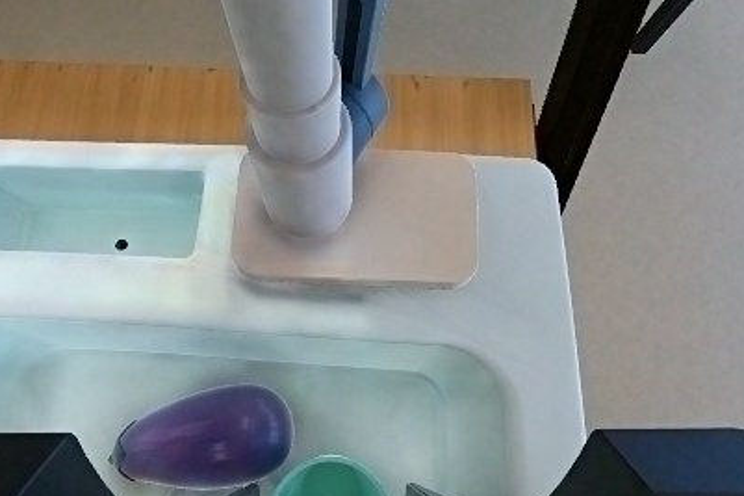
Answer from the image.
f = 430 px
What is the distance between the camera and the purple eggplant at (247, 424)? About 15.9 cm.
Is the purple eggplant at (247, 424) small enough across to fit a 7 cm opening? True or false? True.
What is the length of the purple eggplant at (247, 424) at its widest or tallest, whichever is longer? About 7.6 cm.
